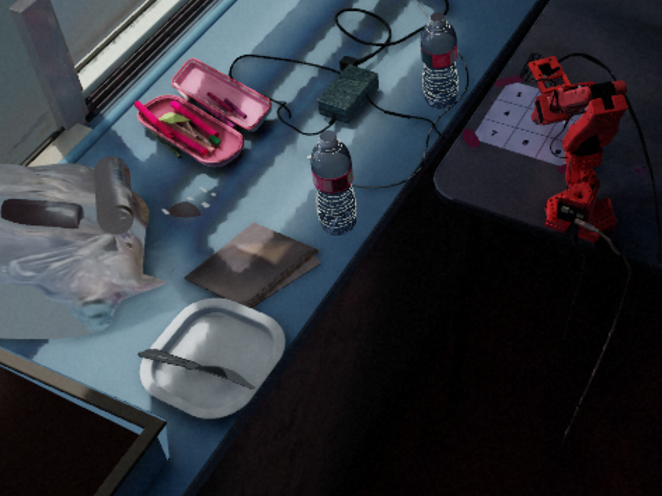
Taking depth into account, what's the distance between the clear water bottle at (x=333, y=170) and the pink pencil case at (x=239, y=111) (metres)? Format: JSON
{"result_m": 0.39}

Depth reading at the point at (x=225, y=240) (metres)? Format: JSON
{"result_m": 1.61}

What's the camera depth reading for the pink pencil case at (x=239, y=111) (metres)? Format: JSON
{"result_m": 1.79}

